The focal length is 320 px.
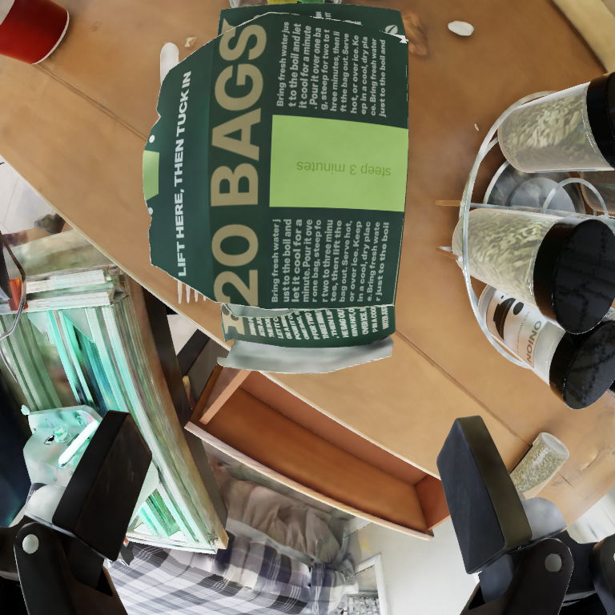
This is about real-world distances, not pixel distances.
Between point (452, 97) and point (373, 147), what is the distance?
12.2 centimetres

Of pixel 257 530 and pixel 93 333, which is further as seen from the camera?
pixel 257 530

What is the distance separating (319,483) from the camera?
17.62 inches

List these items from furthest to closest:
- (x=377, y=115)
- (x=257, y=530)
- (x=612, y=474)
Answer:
(x=257, y=530) > (x=612, y=474) > (x=377, y=115)

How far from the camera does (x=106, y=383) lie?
0.341 meters

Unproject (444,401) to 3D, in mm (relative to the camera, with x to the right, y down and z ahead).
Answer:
(109, 75, 230)

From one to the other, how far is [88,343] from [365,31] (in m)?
0.390

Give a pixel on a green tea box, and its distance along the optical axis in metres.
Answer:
(309, 130), 0.089 metres

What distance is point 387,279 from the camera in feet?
0.363

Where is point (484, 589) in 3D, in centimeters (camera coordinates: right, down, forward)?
(3.9, 6.3, 4.3)

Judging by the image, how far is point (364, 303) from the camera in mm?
112

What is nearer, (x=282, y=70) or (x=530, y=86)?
(x=282, y=70)

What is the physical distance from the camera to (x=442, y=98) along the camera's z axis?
0.513 feet

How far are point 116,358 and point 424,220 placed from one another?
315mm

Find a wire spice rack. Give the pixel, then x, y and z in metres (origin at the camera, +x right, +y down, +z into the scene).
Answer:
(559, 194), at (0.177, -0.079, 0.165)

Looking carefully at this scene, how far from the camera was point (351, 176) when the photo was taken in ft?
0.316

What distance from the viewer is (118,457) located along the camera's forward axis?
0.210 feet

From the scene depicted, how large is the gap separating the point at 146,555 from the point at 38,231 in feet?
3.624

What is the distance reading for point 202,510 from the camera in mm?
433
